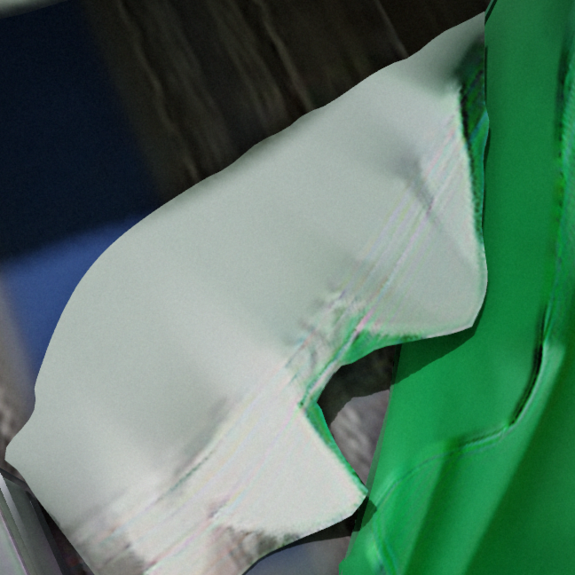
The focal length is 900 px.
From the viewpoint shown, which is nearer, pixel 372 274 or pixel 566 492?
pixel 566 492

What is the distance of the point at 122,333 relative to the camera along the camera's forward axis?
0.28m

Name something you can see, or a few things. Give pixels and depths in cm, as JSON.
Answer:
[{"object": "white plastic wrapper", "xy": [331, 247], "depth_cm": 27.2}]

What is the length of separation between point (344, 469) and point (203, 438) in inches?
1.74

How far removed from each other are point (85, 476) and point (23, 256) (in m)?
0.08

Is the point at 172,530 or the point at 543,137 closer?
the point at 543,137

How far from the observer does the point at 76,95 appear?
315 millimetres

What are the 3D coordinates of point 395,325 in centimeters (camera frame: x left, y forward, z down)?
(-3.1, 25.8, 1.1)

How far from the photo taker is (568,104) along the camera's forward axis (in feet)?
0.71

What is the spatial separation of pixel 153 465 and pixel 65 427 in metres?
0.03

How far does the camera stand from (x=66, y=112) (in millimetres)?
312

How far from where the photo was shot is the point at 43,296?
0.29m

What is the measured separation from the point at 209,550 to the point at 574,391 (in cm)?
11.9

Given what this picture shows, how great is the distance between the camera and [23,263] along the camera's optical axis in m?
0.29

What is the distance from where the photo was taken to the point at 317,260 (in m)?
0.27

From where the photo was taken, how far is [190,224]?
29.3 cm

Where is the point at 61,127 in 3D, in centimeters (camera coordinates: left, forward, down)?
(7.8, 31.0, -5.5)

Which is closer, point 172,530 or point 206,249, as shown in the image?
point 172,530
